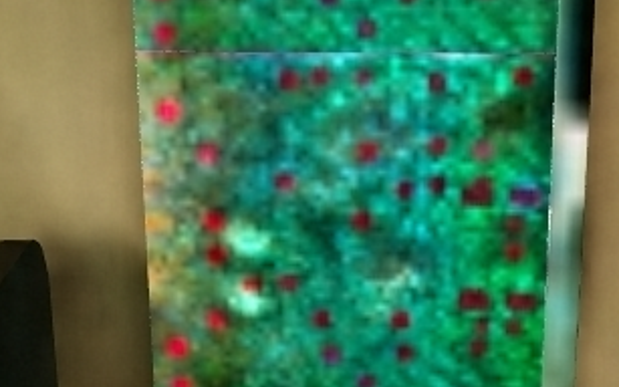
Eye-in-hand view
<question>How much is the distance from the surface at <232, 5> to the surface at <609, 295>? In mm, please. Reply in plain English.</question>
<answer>It's about 38 mm.</answer>
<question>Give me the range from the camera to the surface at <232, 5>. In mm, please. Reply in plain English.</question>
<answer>92 mm.</answer>
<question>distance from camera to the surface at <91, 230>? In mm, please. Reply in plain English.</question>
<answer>102 mm, roughly.</answer>
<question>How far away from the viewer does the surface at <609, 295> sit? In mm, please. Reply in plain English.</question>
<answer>About 102 mm.</answer>
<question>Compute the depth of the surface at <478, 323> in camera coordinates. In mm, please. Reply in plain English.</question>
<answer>Estimated at 99 mm.</answer>
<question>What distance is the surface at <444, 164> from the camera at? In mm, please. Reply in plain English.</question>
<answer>It's 95 mm away.</answer>
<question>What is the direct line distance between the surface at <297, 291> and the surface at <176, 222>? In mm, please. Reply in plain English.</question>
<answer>Roughly 11 mm.</answer>
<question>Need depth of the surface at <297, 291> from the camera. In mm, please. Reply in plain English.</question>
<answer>Maybe 99 mm.</answer>
